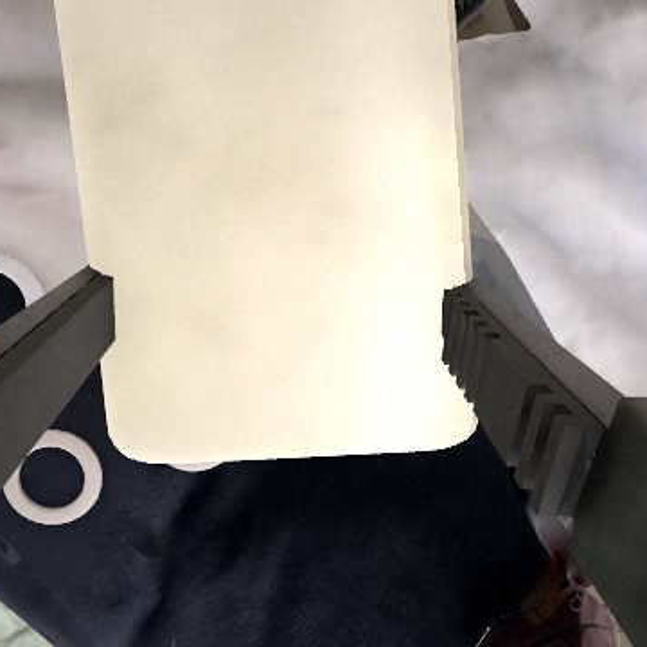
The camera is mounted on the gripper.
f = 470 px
Does the end effector need a leftward or rightward shift to align with the white ring at (8, 263)? Answer in a sentence. I'm going with left.
How far in the gripper's pointing direction does the white ring at (8, 263) lie beyond the fingertips? Tell me briefly. The white ring at (8, 263): 13.6 centimeters.
